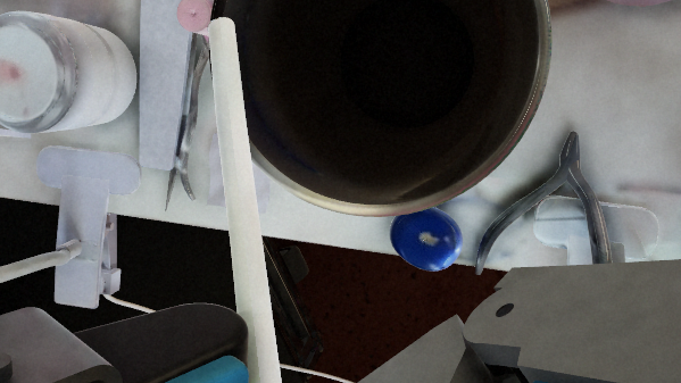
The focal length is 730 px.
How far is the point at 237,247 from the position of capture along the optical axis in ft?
0.425

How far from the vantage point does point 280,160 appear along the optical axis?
0.210 metres

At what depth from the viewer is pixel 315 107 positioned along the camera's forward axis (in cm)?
28.5

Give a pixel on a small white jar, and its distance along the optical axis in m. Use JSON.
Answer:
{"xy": [100, 106], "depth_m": 0.342}

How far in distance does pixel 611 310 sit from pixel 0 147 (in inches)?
15.01

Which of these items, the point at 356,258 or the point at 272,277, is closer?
the point at 272,277

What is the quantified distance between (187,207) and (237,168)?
0.253 m

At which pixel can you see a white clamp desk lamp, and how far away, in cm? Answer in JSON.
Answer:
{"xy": [72, 168], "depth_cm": 38.9}

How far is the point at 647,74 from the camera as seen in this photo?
1.124 feet

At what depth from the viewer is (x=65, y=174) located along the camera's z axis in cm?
39.0

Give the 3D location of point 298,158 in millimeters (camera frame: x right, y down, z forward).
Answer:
(-13, -10, 225)

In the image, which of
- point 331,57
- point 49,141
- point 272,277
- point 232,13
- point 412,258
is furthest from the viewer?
point 272,277

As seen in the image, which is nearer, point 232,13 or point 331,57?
point 232,13

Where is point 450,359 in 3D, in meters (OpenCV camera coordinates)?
(0.016, 0.024, 0.103)

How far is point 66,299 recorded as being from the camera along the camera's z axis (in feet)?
1.290

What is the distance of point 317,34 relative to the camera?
0.299 m

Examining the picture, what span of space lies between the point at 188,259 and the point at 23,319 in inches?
28.65

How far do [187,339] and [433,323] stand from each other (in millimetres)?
1087

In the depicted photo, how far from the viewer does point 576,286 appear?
97mm
